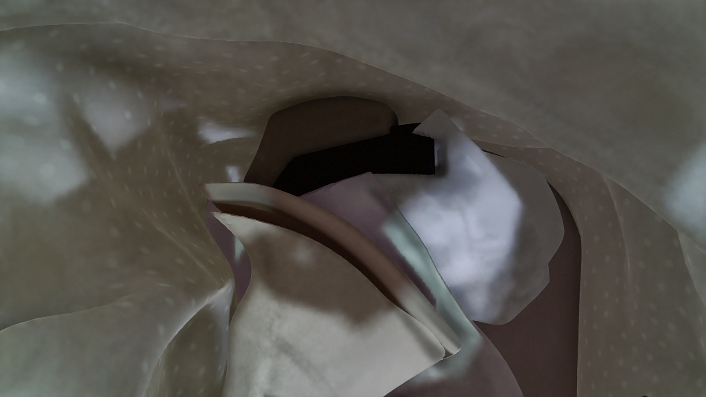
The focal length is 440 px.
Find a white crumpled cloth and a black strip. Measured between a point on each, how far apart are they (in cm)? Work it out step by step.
White crumpled cloth: at (488, 211), depth ~ 27.4 cm
Black strip: at (391, 152), depth ~ 29.8 cm
Offset across the image ~ 7.0 cm
Depth offset = 29.8 - 27.4 = 2.4 cm
Distance = sqrt(offset across the image**2 + depth offset**2) = sqrt(7.0**2 + 2.4**2) = 7.4 cm
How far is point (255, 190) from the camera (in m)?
0.254
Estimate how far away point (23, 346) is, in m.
0.091
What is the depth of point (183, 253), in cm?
20.3
